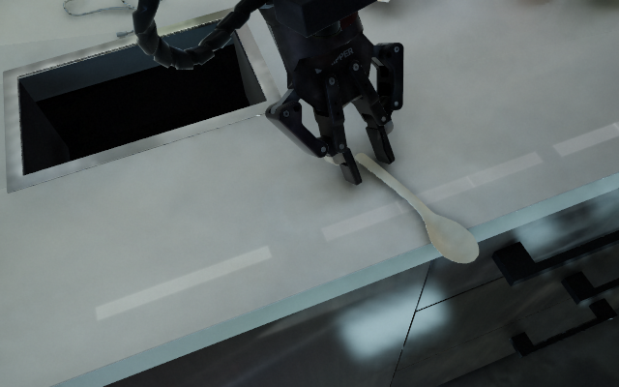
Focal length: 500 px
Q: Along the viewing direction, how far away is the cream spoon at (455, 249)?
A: I'd say 430 millimetres.
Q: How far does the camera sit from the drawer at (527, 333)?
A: I'd say 1050 millimetres.
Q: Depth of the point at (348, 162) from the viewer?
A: It's about 450 millimetres away.
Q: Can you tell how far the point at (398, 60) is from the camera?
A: That's 447 millimetres.
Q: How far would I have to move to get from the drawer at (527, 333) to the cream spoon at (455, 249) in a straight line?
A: That's roughly 744 millimetres.
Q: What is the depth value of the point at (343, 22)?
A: About 384 millimetres.
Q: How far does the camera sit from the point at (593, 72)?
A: It's 541 millimetres away.
